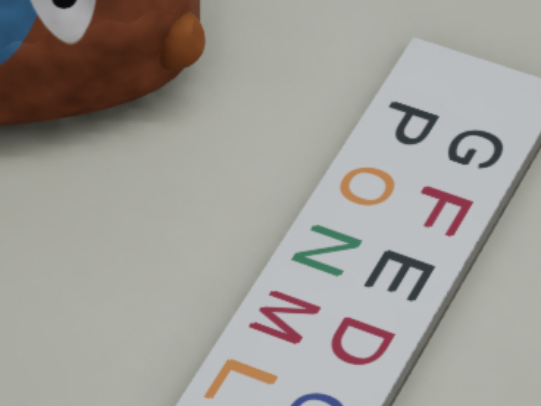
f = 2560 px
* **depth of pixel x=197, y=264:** 73.6 centimeters
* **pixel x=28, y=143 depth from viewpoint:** 77.0 centimeters
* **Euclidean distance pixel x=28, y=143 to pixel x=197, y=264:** 7.1 centimeters
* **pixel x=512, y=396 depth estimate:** 70.1 centimeters
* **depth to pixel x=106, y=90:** 75.6 centimeters
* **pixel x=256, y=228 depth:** 74.4 centimeters
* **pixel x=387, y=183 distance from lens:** 74.9 centimeters
